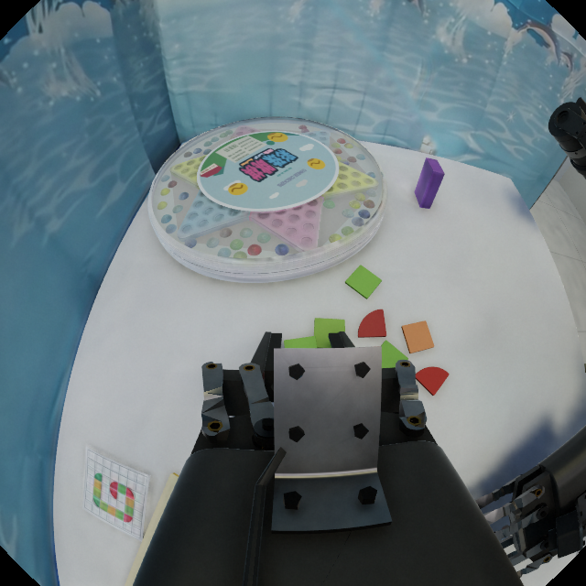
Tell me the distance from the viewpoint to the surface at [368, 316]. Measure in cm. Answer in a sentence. It's about 22.6 cm away.
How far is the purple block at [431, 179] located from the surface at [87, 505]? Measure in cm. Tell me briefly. 49.2 cm
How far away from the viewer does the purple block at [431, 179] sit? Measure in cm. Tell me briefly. About 25.9 cm from the camera.
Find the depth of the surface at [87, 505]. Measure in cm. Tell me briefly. Close to 13.5 cm.
